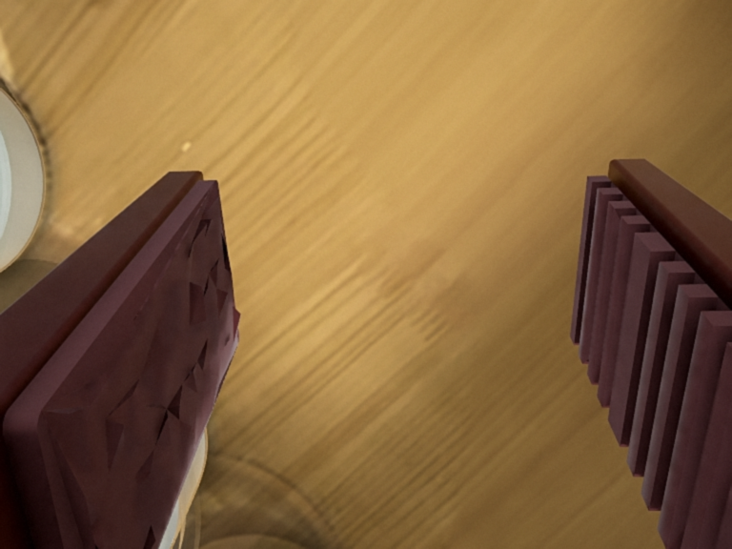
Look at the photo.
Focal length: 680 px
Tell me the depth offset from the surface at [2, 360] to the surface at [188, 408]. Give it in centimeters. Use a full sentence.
The depth of the surface at [188, 408] minus the depth of the surface at [2, 360] comes out to 2.2cm.
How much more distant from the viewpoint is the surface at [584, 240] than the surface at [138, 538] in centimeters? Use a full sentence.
With the surface at [138, 538] set to zero depth, the surface at [584, 240] sits at 2.4cm.
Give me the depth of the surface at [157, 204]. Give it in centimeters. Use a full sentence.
The scene depth at the surface at [157, 204] is 6.6cm.
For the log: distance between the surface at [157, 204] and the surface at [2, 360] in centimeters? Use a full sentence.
The distance from the surface at [157, 204] to the surface at [2, 360] is 2.8cm.
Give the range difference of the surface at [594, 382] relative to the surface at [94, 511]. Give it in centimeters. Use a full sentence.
Relative to the camera, the surface at [594, 382] is deeper than the surface at [94, 511] by 2.9cm.
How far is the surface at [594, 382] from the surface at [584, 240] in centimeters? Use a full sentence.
The surface at [594, 382] and the surface at [584, 240] sit about 1.5cm from each other.
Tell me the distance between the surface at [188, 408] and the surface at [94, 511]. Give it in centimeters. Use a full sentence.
A straight line from the surface at [188, 408] to the surface at [94, 511] would be 2.0cm long.
